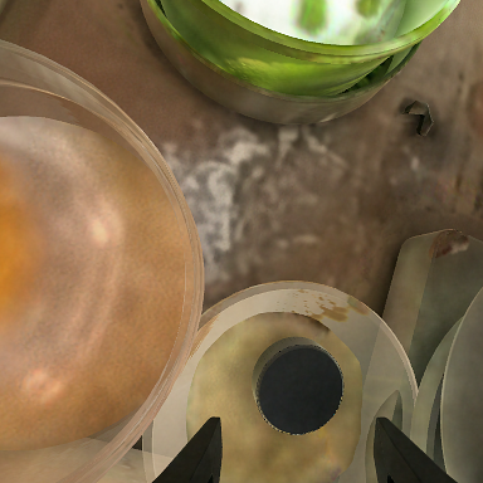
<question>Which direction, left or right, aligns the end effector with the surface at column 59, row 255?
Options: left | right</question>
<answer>left</answer>
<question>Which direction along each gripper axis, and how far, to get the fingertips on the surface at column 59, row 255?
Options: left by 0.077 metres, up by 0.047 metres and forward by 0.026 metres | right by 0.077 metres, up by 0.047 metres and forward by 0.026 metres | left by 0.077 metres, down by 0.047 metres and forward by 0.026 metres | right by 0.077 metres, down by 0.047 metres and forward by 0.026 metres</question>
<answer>left by 0.077 metres, up by 0.047 metres and forward by 0.026 metres</answer>
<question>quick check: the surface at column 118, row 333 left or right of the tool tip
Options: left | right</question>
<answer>left</answer>
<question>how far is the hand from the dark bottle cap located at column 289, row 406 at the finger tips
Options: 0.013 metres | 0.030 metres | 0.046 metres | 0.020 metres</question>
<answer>0.046 metres</answer>
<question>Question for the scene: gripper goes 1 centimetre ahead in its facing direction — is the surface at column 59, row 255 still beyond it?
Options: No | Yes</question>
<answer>Yes</answer>
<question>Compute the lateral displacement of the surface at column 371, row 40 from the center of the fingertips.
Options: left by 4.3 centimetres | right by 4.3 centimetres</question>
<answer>right by 4.3 centimetres</answer>
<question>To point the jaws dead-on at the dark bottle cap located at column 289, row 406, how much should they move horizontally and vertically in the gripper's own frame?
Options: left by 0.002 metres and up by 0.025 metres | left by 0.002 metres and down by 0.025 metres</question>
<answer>left by 0.002 metres and down by 0.025 metres</answer>
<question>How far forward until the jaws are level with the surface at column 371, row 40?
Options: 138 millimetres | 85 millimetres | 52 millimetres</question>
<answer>138 millimetres</answer>
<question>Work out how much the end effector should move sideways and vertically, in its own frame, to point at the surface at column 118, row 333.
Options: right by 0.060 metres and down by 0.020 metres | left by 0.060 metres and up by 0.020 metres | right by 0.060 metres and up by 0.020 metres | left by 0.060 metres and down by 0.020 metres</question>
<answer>left by 0.060 metres and up by 0.020 metres</answer>
